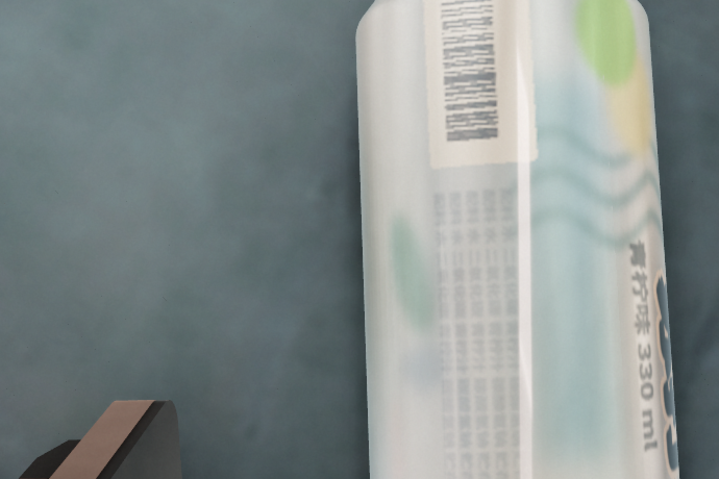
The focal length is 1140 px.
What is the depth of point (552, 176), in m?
0.191
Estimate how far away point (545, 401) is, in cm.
18.6
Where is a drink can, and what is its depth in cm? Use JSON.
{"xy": [455, 248], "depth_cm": 19.0}
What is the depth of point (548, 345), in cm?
18.7
